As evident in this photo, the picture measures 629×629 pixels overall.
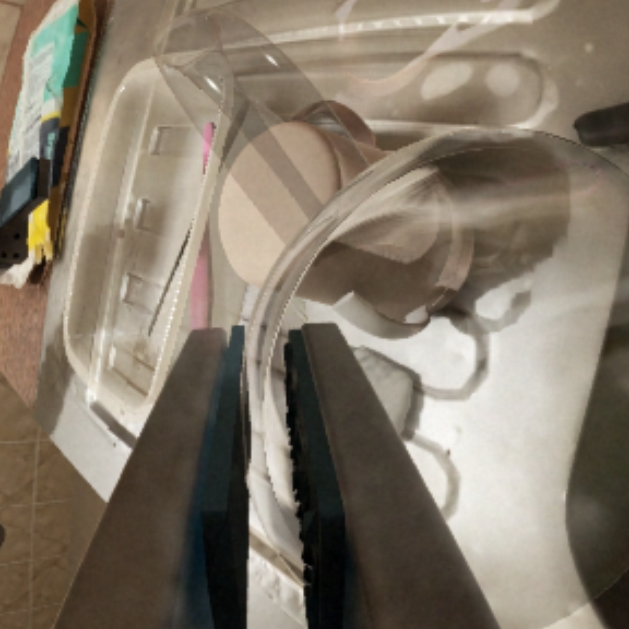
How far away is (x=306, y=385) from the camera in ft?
0.219

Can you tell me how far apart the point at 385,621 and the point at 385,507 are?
1.2 cm

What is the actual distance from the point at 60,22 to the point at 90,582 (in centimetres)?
67.3

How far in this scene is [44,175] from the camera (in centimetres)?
22.6

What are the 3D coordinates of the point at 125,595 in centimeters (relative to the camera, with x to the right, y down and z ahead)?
(-1.2, 1.8, 3.1)

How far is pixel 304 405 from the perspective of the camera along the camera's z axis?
6.1 centimetres

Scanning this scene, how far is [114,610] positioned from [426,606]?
19 millimetres

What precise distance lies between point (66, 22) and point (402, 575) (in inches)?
26.36

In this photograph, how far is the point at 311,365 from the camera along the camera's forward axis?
73mm

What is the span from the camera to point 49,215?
0.552 m

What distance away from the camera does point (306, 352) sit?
0.258ft

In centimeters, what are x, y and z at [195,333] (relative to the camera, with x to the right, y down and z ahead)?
(-1.9, 0.3, 8.8)

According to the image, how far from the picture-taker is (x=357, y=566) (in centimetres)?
3.5

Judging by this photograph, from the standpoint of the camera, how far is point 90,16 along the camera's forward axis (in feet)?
1.802

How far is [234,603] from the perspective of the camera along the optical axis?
43mm

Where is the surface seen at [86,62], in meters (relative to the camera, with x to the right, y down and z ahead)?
(-0.252, -0.292, 0.561)
